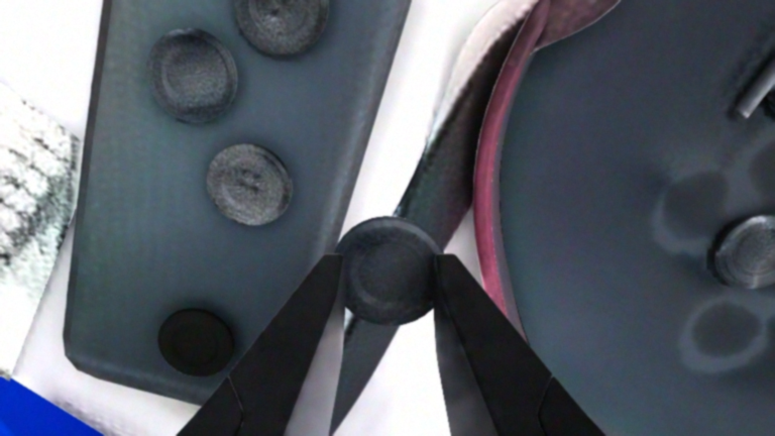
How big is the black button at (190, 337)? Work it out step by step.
Physical size ≈ 2.5 cm
Edge pixels: (169, 315), (222, 369)
Size in pixels = sqrt((222 - 169)^2 + (369 - 315)^2) = 76 px
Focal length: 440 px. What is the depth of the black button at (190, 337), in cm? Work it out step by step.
Depth = focal length * physical size / size in pixels = 440 * 2.5 / 76 = 14.5 cm
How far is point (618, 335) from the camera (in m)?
0.152
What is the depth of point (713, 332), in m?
0.151
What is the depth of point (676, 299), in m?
0.148
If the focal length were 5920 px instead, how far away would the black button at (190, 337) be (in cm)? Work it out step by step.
Depth = focal length * physical size / size in pixels = 5920 * 2.5 / 76 = 194.7 cm
